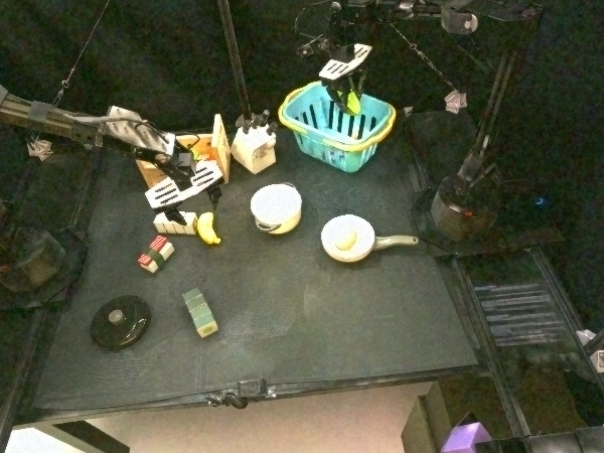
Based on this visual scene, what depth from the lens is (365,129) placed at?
3.660 ft

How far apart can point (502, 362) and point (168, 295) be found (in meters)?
0.65

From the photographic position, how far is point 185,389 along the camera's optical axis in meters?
0.76

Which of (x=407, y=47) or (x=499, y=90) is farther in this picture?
(x=407, y=47)

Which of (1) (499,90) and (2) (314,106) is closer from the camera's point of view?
(1) (499,90)

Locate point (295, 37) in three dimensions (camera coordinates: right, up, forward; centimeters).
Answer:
(-1.6, 45.9, 104.3)

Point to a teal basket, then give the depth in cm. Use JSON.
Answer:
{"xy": [316, 92], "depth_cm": 112.8}

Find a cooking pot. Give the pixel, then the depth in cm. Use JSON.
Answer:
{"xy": [285, 208], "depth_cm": 101.8}

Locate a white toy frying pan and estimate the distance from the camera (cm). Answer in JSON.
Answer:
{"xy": [369, 242], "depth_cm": 93.1}

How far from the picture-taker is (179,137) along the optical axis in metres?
1.11

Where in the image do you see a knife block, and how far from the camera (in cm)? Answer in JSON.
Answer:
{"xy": [244, 153], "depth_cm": 107.1}

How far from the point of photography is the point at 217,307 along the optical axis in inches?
34.06

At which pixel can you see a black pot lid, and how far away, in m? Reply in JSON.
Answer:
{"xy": [126, 317], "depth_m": 0.846}

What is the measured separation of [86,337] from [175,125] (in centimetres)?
62.4

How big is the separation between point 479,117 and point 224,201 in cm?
71.3

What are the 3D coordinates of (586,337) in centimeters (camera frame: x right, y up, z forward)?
(48.9, -19.1, 72.9)

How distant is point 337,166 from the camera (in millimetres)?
1082

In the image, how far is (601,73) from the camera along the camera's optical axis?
0.77 meters

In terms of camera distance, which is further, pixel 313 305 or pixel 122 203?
pixel 122 203

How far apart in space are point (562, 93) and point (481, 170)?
9.28 inches

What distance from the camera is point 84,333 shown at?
2.790ft

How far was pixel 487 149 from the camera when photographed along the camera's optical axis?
2.515 ft
